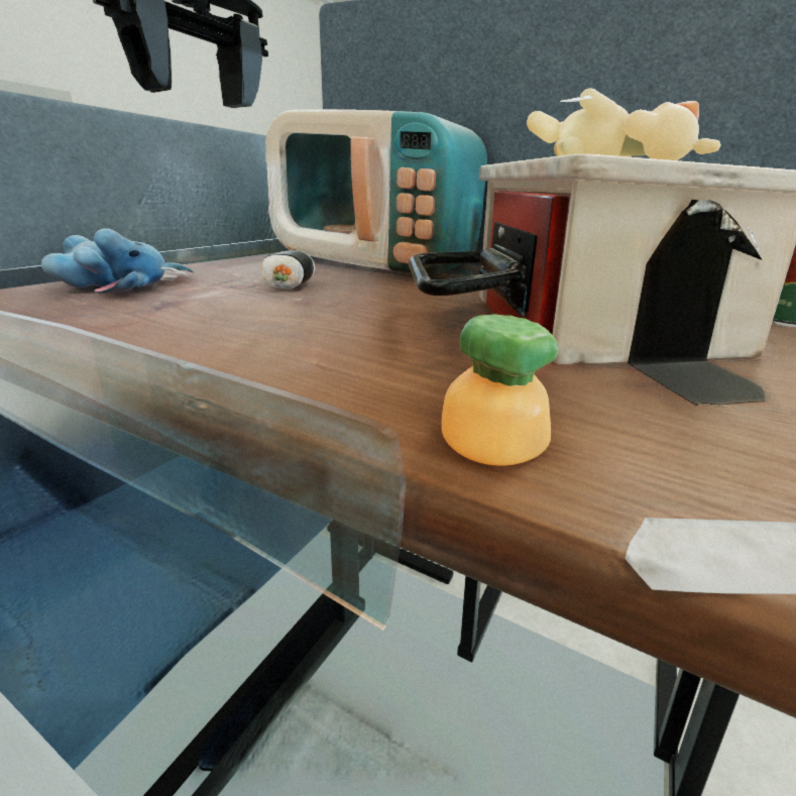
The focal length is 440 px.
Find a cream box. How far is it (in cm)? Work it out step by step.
Position in the image: (721, 251)
Opposite edges: (643, 373), (660, 159)
Apparent size = √((660 − 643)² + (373 − 159)²) = 215 px
Physical size ≈ 10.4 cm
Distance from the camera = focal length × physical size ÷ apparent size = 440 × 10.4 ÷ 215 = 21.3 cm
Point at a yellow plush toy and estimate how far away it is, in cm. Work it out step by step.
Position in the image: (600, 128)
Opposite edges: (526, 120), (699, 127)
Apparent size = √((699 − 526)² + (127 − 120)²) = 173 px
Physical size ≈ 8.1 cm
Distance from the camera = focal length × physical size ÷ apparent size = 440 × 8.1 ÷ 173 = 20.6 cm
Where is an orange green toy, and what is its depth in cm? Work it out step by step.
Position in the image: (503, 417)
Opposite edges: (493, 464), (505, 315)
Apparent size = √((505 − 493)² + (464 − 315)²) = 149 px
Physical size ≈ 4.9 cm
Distance from the camera = focal length × physical size ÷ apparent size = 440 × 4.9 ÷ 149 = 14.5 cm
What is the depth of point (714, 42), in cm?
37.5
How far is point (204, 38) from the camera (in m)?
0.28
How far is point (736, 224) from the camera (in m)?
0.22
